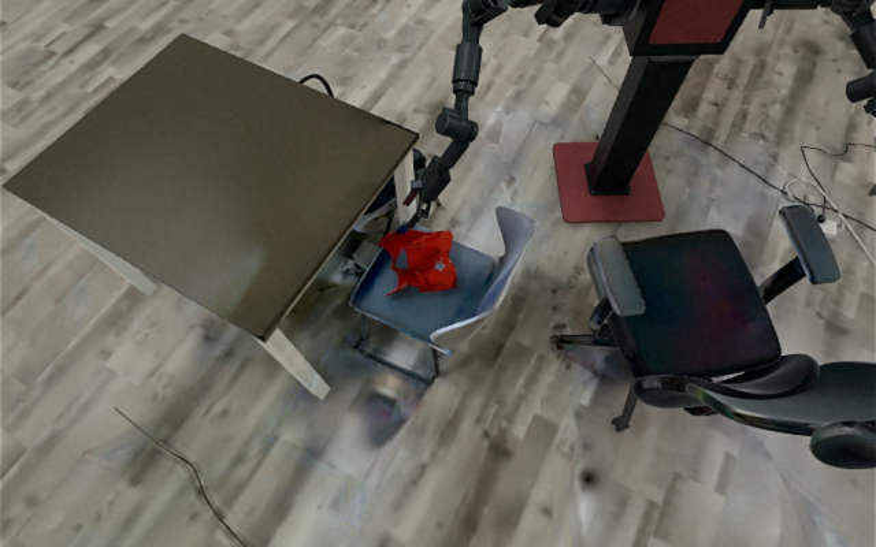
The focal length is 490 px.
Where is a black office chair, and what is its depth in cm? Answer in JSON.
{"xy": [676, 307], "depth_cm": 158.8}
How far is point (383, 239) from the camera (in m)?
1.670
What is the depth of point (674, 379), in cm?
135.2
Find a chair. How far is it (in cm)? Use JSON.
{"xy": [486, 278], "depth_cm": 169.6}
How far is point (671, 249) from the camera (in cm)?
168.4
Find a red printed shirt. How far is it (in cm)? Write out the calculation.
Location: (430, 271)
Edge pixels: (414, 229), (420, 292)
Span in the image = sqrt((420 - 414)**2 + (292 - 229)**2) = 63 px
Physical span ~ 20.9 cm
Depth = focal length * physical span / span in the image = 490 * 20.9 / 63 = 162.6 cm
